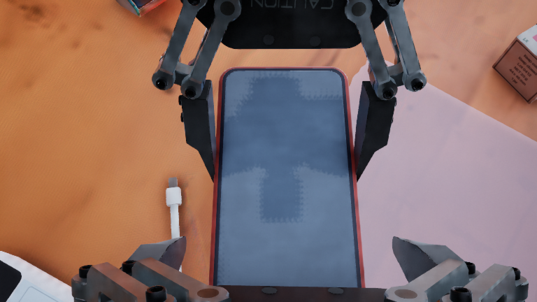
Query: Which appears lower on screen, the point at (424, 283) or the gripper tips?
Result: The point at (424, 283)
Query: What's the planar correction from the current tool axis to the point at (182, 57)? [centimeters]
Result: Left: 8.3 centimeters and up: 10.5 centimeters
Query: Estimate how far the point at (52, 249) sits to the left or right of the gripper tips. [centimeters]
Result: Left: 16.2 centimeters
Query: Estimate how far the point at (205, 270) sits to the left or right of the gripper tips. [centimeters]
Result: Left: 5.4 centimeters
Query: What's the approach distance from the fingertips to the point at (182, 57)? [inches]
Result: About 6.5 inches
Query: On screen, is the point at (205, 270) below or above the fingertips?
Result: Below
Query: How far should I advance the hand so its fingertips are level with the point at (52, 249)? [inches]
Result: About 3.3 inches
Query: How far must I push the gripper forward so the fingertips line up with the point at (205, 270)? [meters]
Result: About 0.077 meters
